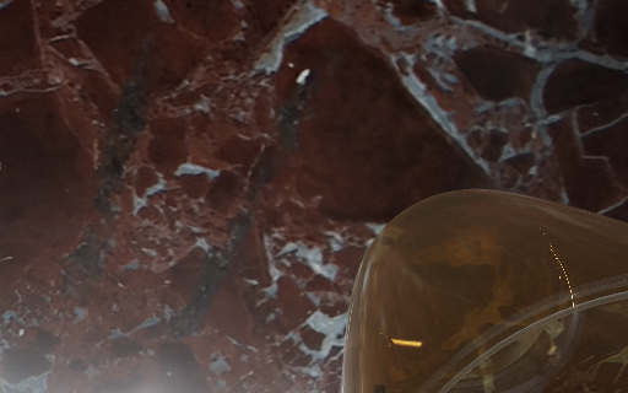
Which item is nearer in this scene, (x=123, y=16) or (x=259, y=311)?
(x=123, y=16)

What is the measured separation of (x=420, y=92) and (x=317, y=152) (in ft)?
0.135

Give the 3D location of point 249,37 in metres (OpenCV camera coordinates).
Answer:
(-0.021, -0.053, 0.203)

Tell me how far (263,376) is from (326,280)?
0.147ft

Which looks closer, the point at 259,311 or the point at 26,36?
the point at 26,36

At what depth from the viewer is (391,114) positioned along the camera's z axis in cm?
21.2

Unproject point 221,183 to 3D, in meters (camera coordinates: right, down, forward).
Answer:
(-0.032, -0.004, 0.213)

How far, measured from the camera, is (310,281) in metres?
0.224

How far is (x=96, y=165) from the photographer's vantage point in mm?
209

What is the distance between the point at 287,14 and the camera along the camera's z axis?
202 millimetres

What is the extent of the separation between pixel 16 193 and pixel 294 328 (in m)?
0.109

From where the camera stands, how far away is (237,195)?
215 mm

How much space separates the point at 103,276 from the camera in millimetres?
218

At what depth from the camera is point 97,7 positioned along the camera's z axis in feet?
0.648

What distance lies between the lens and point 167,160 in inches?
8.28

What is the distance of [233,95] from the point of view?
0.207 metres

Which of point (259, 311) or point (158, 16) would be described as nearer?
point (158, 16)

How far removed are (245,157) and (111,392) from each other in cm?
10.3

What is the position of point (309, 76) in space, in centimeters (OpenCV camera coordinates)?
(-0.1, -4.1, 20.7)

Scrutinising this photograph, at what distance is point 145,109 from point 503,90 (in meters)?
0.123

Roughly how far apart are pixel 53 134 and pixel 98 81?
0.024m
